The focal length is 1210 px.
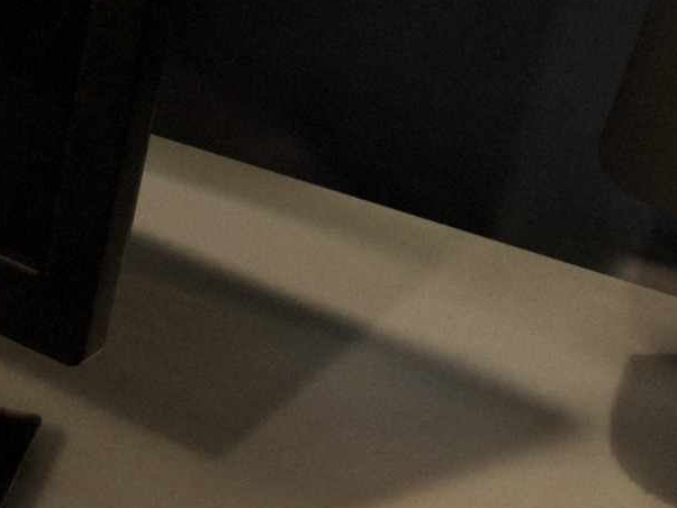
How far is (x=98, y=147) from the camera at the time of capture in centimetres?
29.4

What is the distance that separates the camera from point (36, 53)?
0.967 feet

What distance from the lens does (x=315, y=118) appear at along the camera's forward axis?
24.94 inches

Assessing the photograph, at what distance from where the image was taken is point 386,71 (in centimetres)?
61.2

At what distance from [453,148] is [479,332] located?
0.124 meters

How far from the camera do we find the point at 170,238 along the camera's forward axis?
54.6 cm

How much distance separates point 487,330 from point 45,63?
289mm

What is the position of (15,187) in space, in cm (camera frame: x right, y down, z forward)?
(-8.3, -1.7, 30.8)

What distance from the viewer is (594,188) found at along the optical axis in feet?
2.011

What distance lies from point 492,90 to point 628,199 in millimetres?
87

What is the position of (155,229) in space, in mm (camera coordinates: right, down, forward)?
(-83, -11, 550)

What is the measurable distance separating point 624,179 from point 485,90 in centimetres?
23.2

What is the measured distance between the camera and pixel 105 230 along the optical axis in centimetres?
30.1

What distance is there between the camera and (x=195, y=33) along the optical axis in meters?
0.628

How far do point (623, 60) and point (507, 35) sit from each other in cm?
5.5

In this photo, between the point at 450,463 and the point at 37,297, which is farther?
the point at 450,463

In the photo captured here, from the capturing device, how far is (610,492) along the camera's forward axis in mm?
459

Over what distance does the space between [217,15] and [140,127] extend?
13.23 inches

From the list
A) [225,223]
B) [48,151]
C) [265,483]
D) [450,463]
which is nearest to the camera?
[48,151]

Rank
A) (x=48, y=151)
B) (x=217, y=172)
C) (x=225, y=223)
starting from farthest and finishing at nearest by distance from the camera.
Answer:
(x=217, y=172), (x=225, y=223), (x=48, y=151)

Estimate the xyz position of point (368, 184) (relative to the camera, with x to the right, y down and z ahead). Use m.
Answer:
(0.016, -0.036, 0.644)

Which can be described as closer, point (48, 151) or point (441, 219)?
point (48, 151)

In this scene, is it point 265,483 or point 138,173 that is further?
point 265,483
